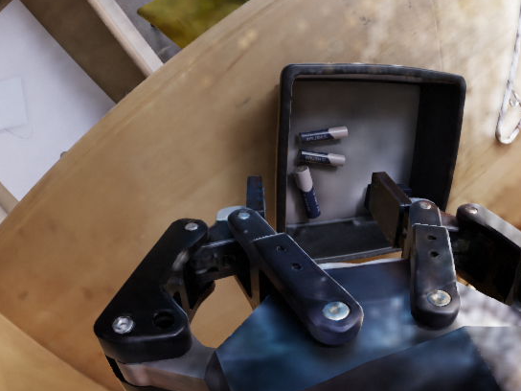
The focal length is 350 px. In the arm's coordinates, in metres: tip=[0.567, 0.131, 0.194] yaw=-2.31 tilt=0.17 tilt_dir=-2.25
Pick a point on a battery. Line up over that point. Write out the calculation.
Battery: pixel (309, 200)
Spot straight below the gripper: (264, 128)
Gap right in the image: about 0.037 m
Gap up in the image: about -0.065 m
Image right, in the arm's axes = (cos(yaw), sin(yaw)) = (cos(-2.31), sin(-2.31)) = (-0.674, -0.739)
Image up, in the arm's axes = (-sin(yaw), cos(yaw)) = (0.739, -0.674)
Move = gap right * image right + gap up * image up = 0.037 * (-0.674, -0.739) + (-0.065) * (0.739, -0.674) = (-0.073, 0.016) m
Target = tip + move = (0.567, 0.131) + (-0.073, 0.016) = (0.494, 0.147) m
Distance to move = sqrt((-0.073)^2 + 0.016^2) = 0.075 m
Already lined up (within 0.02 m)? 0.075 >= 0.02, so no
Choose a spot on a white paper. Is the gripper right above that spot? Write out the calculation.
White paper: pixel (26, 155)
Spot straight below the gripper: (264, 128)
Gap right in the image: about -0.304 m
Gap up in the image: about -0.043 m
Image right, in the arm's axes = (cos(yaw), sin(yaw)) = (cos(-2.31), sin(-2.31)) = (-0.674, -0.739)
Image up, in the arm's axes = (-sin(yaw), cos(yaw)) = (0.739, -0.674)
Move = gap right * image right + gap up * image up = -0.304 * (-0.674, -0.739) + (-0.043) * (0.739, -0.674) = (0.173, 0.254) m
Target = tip + move = (0.567, 0.131) + (0.173, 0.254) = (0.740, 0.385) m
Distance to move = sqrt(0.173^2 + 0.254^2) = 0.307 m
Lined up (within 0.02 m)? 0.307 >= 0.02, so no
